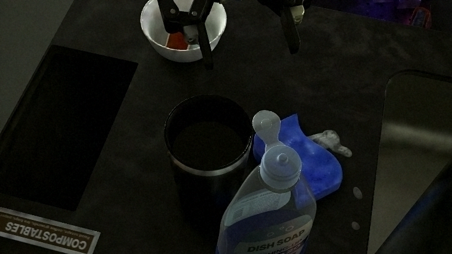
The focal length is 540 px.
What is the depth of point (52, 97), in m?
0.923
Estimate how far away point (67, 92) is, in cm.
97.6
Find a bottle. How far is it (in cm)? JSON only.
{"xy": [261, 209], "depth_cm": 45.7}
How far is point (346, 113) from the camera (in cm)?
73.7
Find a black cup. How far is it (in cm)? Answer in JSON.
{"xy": [206, 142], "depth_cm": 56.7}
